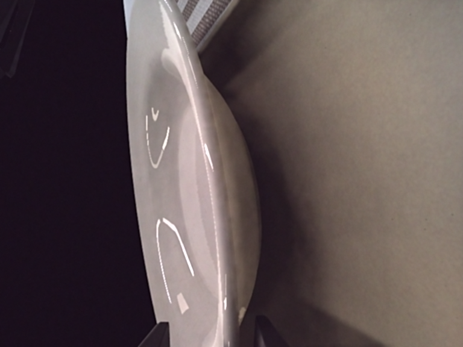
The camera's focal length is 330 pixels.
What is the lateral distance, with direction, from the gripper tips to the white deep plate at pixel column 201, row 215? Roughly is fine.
Left: 1 cm.
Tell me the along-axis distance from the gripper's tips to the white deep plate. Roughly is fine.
About 10 cm.
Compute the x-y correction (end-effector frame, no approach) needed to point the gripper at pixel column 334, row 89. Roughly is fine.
Right: 4 cm; up: 7 cm.
